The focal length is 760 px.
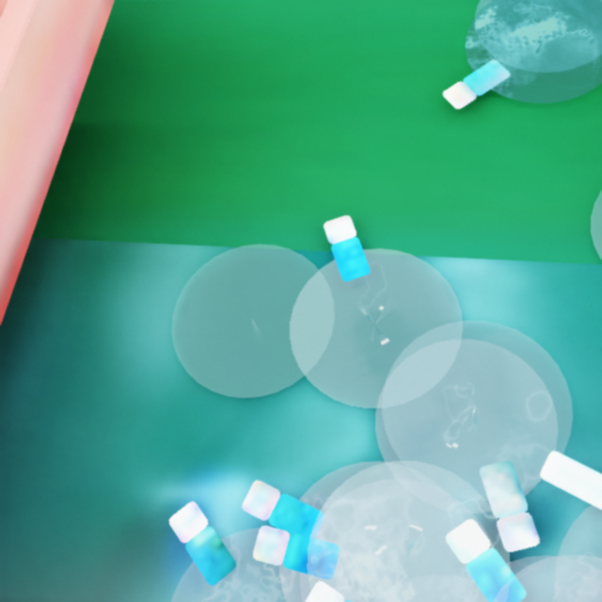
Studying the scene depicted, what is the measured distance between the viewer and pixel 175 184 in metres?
0.227

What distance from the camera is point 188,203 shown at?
0.224m

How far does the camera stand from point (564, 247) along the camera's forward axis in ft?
0.650

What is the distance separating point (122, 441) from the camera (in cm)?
19.5

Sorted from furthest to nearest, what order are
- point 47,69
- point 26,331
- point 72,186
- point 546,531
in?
point 72,186
point 26,331
point 47,69
point 546,531

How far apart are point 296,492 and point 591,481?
0.067 meters

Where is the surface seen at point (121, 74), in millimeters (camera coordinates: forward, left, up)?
(249, 59, 74)

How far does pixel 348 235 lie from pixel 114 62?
107 millimetres

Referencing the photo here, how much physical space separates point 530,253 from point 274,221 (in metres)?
0.070

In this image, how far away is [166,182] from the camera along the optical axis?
0.749 ft

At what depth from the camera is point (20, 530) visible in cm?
19.0

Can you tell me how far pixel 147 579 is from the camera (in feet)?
0.589

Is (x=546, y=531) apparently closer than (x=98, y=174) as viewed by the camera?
Yes

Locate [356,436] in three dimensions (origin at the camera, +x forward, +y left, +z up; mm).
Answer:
(185, -13, -33)

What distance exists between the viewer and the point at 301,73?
0.237 m

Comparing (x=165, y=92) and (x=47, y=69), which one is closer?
(x=47, y=69)

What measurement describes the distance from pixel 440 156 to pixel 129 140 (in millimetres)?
96
